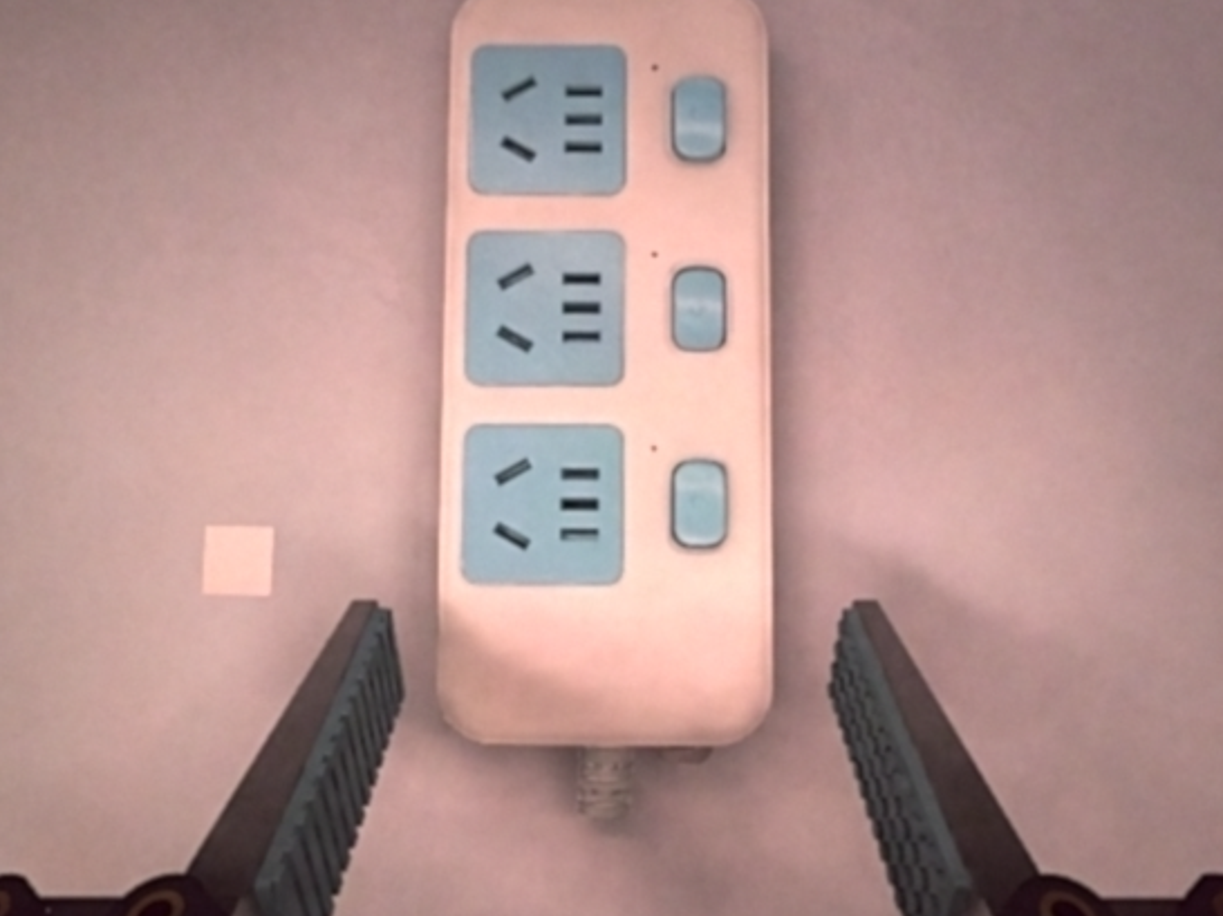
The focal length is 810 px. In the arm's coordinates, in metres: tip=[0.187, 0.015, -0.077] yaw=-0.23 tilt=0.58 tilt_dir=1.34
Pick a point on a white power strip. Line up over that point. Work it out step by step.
White power strip: pixel (590, 86)
Spot straight below the gripper: (616, 602)
Error right in the image ≈ -0.005 m
Error up in the image ≈ 0.113 m
Image right, in the arm's axes = (cos(yaw), sin(yaw)) = (cos(-0.23), sin(-0.23)) = (0.974, -0.228)
Image up, in the arm's axes = (-sin(yaw), cos(yaw)) = (0.228, 0.974)
Move = error right × image right + error up × image up = -0.005 × (0.974, -0.228) + 0.113 × (0.228, 0.974) = (0.021, 0.111) m
Target = tip + move = (0.187, 0.015) + (0.021, 0.111) = (0.208, 0.126) m
Length of the move = √(0.021² + 0.111²) = 0.113 m
Already lined up (within 0.02 m)? 0.113 ≥ 0.02, so no
